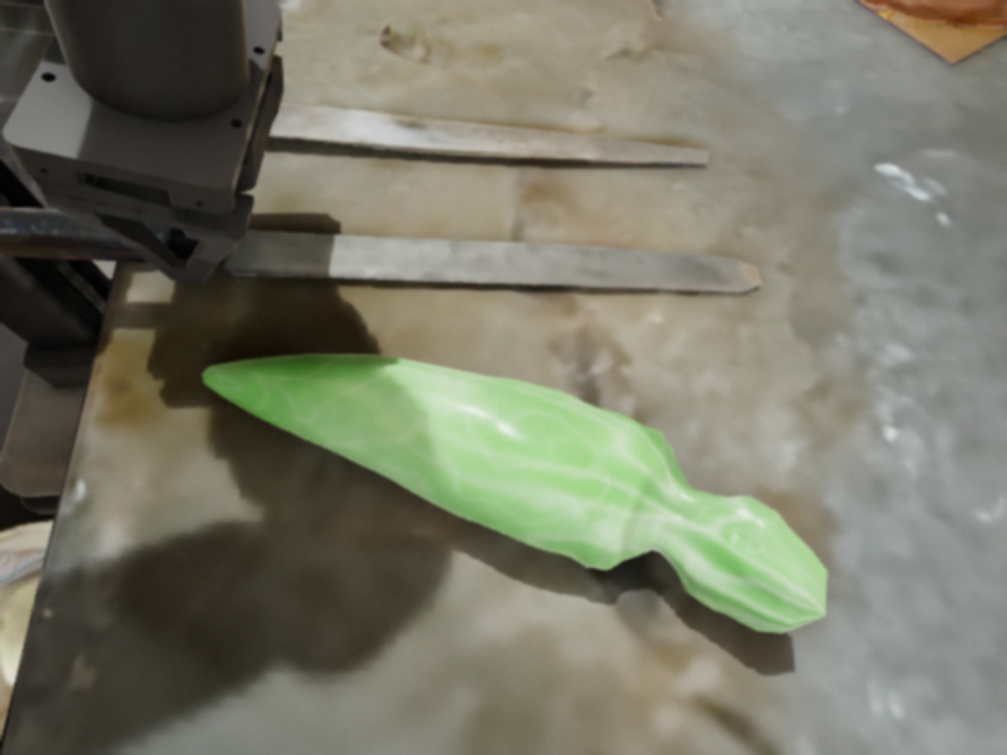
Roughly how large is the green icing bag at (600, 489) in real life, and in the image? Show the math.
True size ≈ 21.9 cm
Endpoints: (262, 358), (825, 576)
Size in pixels = √((825 − 262)² + (576 − 358)²) = 604 px
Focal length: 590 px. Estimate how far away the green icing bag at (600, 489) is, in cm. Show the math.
Distance = focal length × true size ÷ size in pixels = 590 × 21.9 ÷ 604 = 21.4 cm
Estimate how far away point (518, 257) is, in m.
0.303
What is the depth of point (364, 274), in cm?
29.3
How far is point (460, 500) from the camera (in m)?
0.215
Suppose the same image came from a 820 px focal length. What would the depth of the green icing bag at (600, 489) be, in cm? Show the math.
Distance = focal length × true size ÷ size in pixels = 820 × 21.9 ÷ 604 = 29.7 cm
